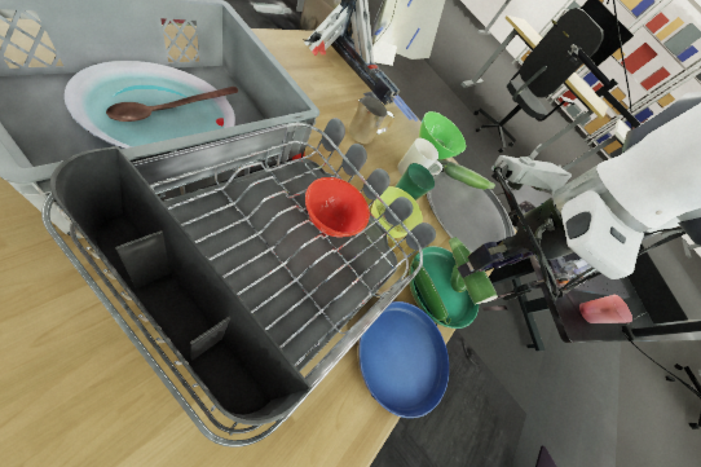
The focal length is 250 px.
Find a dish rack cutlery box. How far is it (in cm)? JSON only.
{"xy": [248, 370], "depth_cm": 29.2}
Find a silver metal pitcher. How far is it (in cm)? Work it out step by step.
Location: (364, 132)
Edges: (351, 136), (383, 104)
Size in the image = √((383 − 351)² + (136 − 104)²) = 45 px
Real size ≈ 10.8 cm
Depth = focal length × real size / size in the image = 250 × 10.8 / 45 = 60.0 cm
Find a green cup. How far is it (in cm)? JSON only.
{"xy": [410, 181], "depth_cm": 54.5}
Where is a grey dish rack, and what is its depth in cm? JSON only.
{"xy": [232, 150], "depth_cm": 36.4}
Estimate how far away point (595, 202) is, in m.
0.261
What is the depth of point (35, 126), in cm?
34.9
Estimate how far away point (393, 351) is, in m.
0.442
